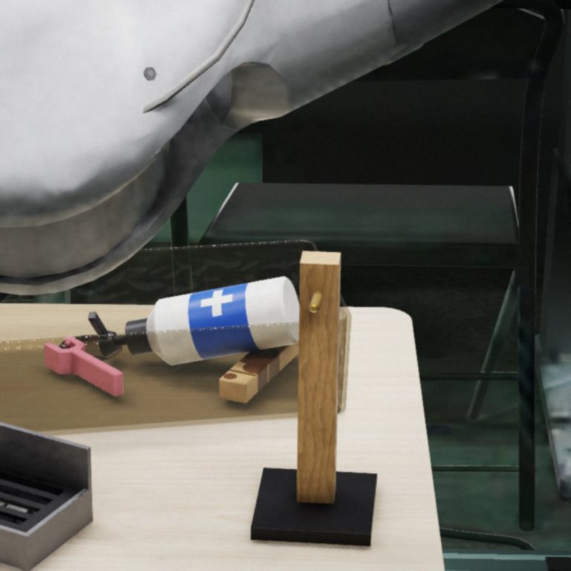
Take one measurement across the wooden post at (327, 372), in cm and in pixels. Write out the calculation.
Physical size ~ 18.6 cm
Edges: (310, 543), (339, 252)
Apparent size = sqrt((339 - 310)**2 + (543 - 252)**2) = 292 px
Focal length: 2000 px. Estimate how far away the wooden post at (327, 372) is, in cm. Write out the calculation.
Depth = focal length * physical size / apparent size = 2000 * 18.6 / 292 = 127.4 cm
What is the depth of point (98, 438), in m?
1.390
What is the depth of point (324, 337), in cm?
124.4
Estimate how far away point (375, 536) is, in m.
1.271
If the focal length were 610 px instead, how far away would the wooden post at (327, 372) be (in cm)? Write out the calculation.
Depth = focal length * physical size / apparent size = 610 * 18.6 / 292 = 38.9 cm
